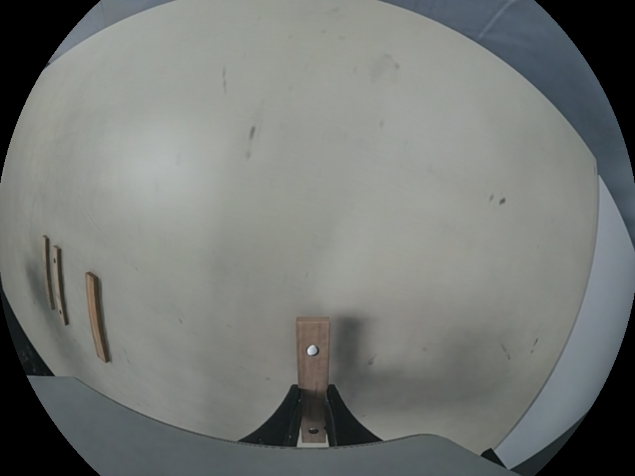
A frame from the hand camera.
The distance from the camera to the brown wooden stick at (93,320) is 13.7cm.
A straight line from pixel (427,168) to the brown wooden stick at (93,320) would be 33.9cm long.
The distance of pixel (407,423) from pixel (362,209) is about 21.0cm.
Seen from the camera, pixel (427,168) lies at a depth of 13.3cm.
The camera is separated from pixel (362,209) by 13.5cm.
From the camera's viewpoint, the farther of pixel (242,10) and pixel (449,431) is pixel (449,431).
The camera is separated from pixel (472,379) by 14.8cm.
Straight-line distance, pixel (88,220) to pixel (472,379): 40.9cm.
